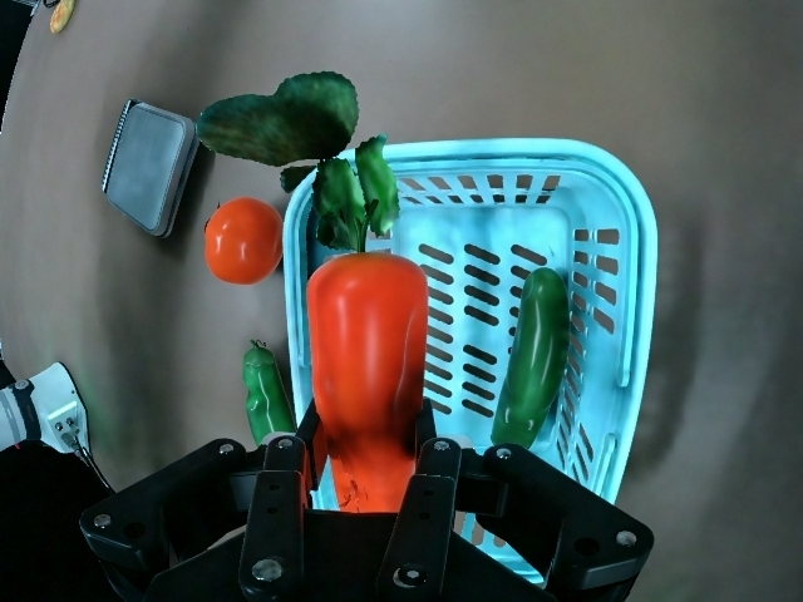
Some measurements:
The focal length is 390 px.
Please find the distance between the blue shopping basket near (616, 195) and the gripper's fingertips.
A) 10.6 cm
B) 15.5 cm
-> B)
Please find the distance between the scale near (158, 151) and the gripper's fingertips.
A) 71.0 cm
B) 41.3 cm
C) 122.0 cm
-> B)
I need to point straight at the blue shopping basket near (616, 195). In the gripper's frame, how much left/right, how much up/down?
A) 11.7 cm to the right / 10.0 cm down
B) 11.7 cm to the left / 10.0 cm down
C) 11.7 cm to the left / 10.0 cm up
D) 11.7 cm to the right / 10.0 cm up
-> D)
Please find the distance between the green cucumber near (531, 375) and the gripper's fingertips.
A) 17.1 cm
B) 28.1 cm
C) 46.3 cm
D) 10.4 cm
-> A)
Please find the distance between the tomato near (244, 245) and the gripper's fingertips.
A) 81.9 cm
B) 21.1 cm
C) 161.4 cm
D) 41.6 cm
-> B)
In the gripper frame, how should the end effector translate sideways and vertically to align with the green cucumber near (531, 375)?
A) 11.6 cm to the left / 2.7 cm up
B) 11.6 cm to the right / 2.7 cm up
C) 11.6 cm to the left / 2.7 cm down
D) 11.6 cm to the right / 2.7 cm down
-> D)
